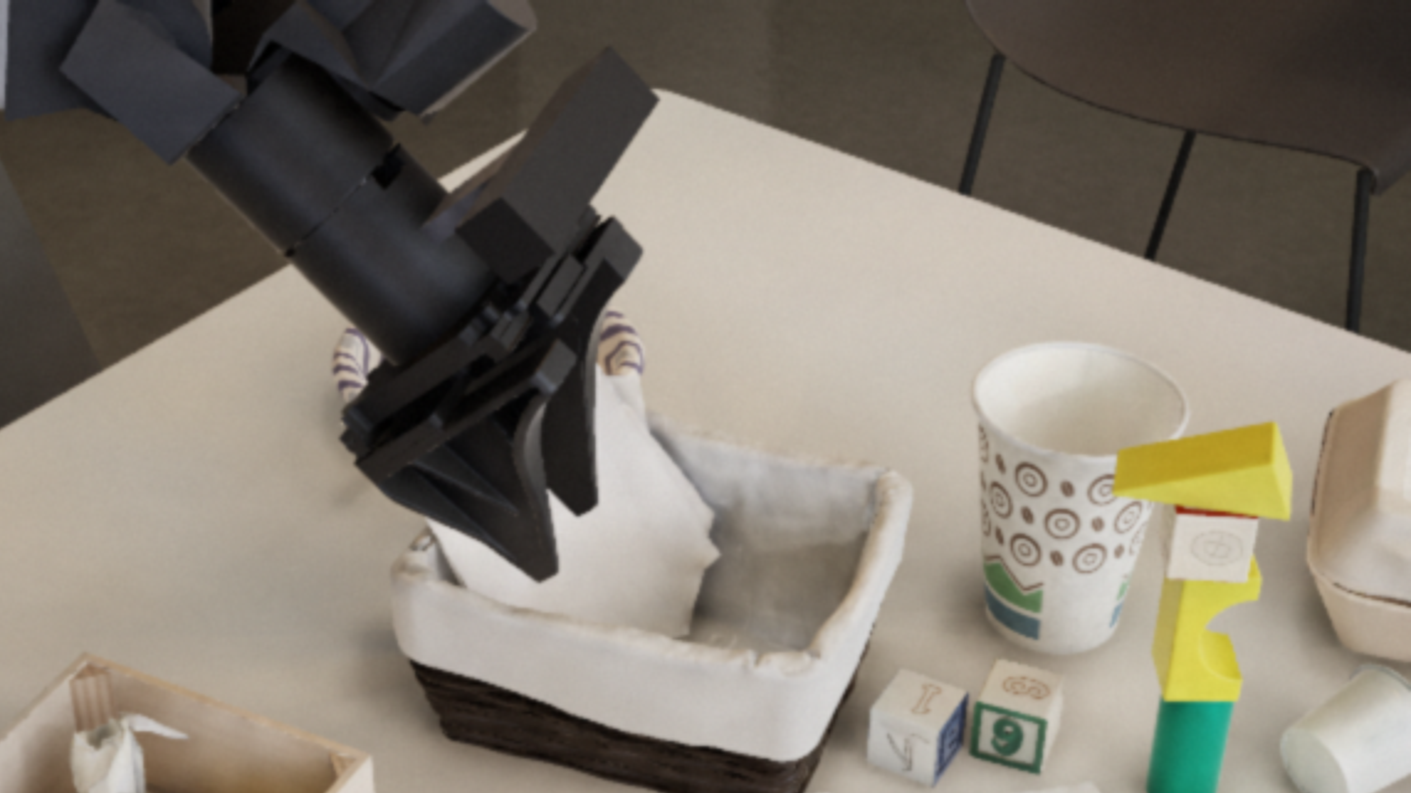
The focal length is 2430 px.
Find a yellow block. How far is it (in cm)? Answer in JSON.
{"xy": [1251, 468], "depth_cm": 87.1}
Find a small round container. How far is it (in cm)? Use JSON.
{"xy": [1370, 727], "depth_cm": 95.7}
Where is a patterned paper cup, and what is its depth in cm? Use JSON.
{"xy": [1063, 487], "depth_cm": 99.1}
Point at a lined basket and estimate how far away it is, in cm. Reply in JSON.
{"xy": [745, 690], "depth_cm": 91.9}
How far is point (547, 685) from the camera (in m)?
0.957
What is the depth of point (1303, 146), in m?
2.016
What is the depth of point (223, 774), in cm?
95.1
